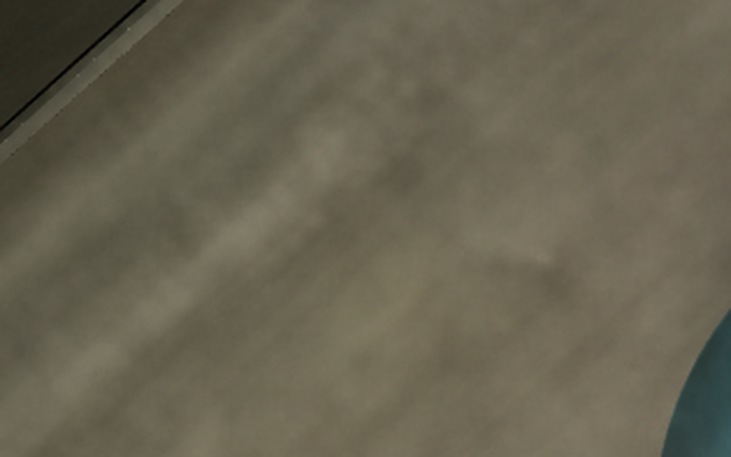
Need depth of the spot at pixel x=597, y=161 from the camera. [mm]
About 276 millimeters.

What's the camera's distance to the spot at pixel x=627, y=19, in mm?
About 272 millimeters.

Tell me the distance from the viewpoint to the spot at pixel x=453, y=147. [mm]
About 277 millimeters.

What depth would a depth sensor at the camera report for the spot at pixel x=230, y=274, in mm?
About 282 millimeters.

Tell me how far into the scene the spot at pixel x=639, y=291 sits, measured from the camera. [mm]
About 279 millimeters.

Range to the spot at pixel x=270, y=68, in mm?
About 269 millimeters.

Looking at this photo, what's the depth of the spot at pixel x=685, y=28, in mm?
About 272 millimeters.

